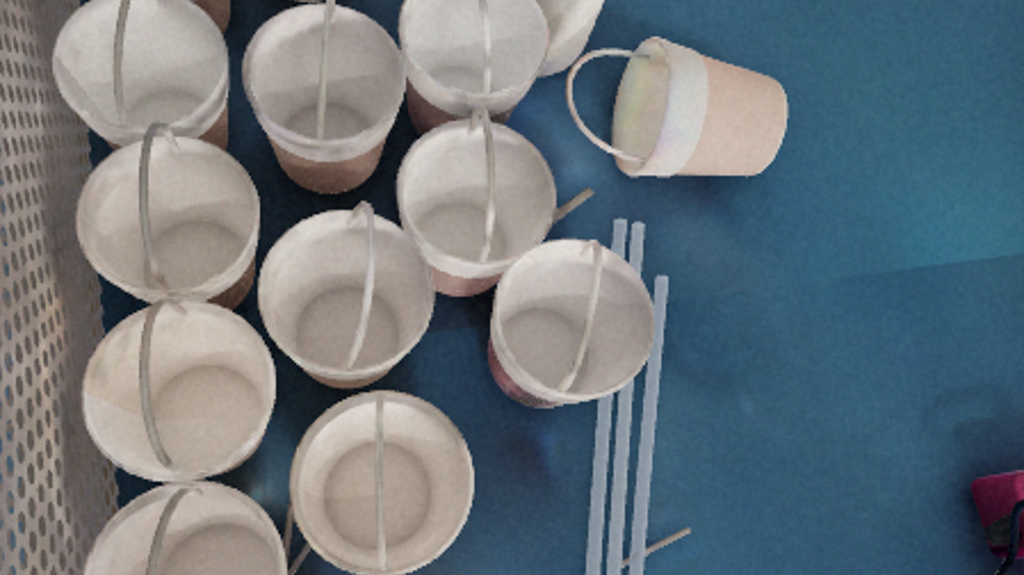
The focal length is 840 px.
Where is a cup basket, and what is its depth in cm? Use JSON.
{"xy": [657, 96], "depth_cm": 49.3}
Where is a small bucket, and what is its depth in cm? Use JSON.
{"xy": [562, 293], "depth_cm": 43.1}
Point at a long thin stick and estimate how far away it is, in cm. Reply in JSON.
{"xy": [641, 500], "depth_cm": 42.6}
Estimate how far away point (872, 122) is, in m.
0.530
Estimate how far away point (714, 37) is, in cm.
52.7
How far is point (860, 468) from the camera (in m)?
0.460
